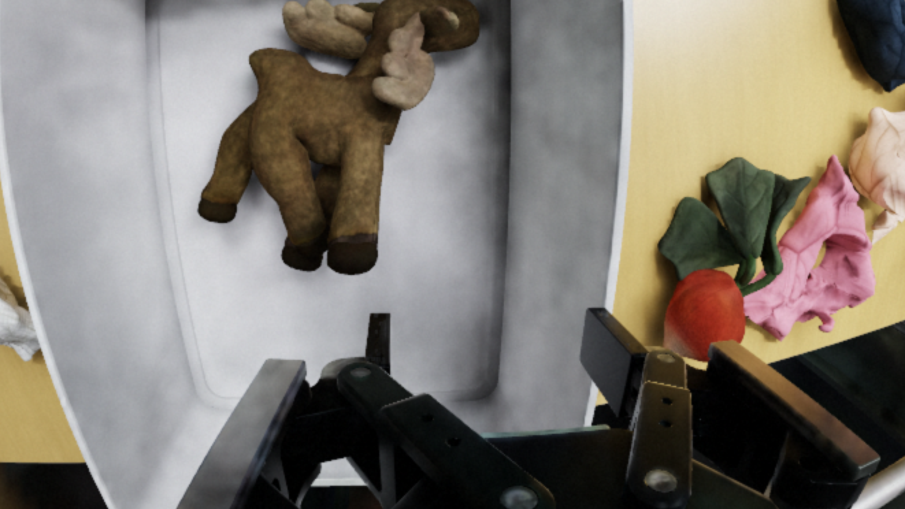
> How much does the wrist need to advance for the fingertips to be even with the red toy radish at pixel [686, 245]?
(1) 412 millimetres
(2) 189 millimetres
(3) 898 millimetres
(2)
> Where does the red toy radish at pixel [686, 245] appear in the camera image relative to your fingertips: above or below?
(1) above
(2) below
(1)
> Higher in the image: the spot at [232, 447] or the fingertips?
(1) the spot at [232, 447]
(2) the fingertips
(2)
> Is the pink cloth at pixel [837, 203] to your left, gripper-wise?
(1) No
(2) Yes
(1)
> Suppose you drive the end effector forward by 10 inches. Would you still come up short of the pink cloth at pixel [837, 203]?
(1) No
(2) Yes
(1)
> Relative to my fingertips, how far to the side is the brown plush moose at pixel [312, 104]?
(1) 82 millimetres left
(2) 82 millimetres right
(1)
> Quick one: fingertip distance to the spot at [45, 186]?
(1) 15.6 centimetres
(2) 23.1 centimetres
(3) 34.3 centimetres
(2)
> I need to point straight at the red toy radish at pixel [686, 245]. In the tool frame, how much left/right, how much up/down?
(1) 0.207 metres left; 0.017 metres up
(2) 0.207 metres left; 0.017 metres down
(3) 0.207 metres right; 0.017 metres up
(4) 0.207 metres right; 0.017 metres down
(4)
